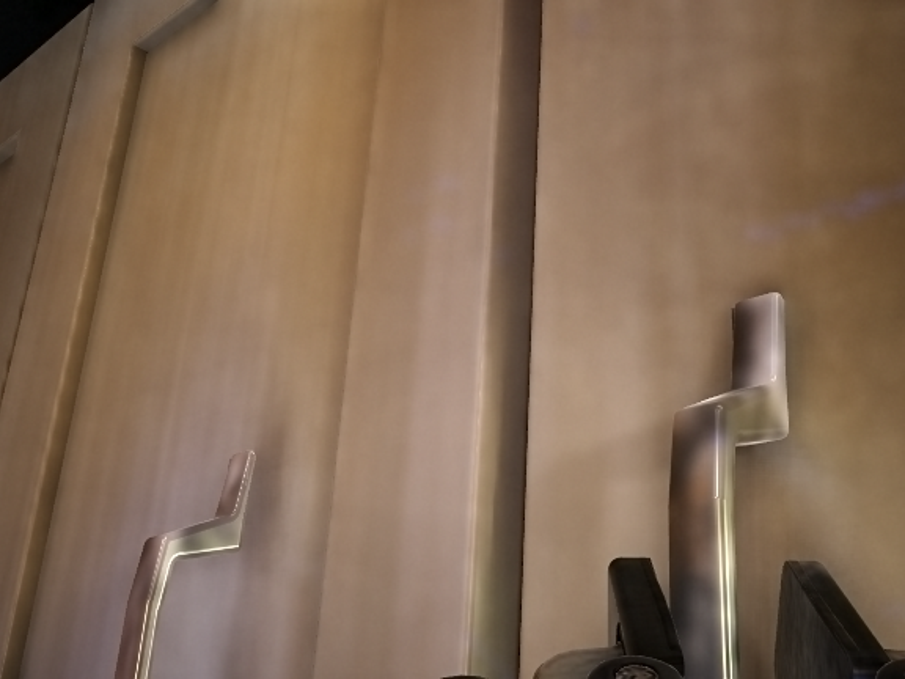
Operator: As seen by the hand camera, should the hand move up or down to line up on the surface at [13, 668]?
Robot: down
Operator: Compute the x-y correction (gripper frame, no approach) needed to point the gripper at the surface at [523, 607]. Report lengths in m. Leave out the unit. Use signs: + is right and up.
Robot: -0.031, -0.022
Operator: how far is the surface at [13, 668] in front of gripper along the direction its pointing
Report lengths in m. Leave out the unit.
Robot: 0.206
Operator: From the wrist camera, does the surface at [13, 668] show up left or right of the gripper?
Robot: left
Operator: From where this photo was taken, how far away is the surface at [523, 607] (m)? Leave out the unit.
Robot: 0.223
